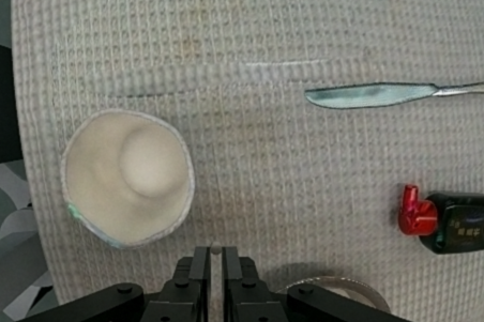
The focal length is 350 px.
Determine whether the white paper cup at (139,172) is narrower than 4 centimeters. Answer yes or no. no
